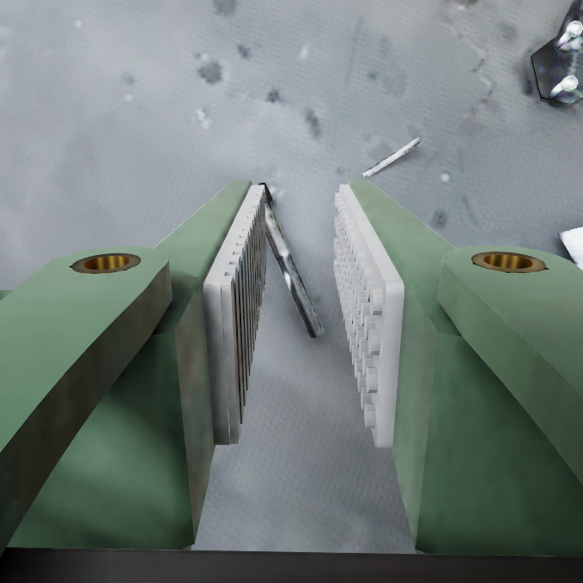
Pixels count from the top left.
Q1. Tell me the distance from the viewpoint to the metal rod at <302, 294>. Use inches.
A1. 6.1 inches.

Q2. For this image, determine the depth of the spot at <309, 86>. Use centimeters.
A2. 16.5 centimeters.

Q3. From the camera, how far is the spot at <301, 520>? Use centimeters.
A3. 15.2 centimeters.

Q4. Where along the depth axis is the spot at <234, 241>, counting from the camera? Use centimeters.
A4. 7.4 centimeters.

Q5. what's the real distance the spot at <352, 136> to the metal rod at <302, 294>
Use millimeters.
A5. 53 millimeters.

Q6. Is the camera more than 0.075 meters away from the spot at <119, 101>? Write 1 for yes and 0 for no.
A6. 1

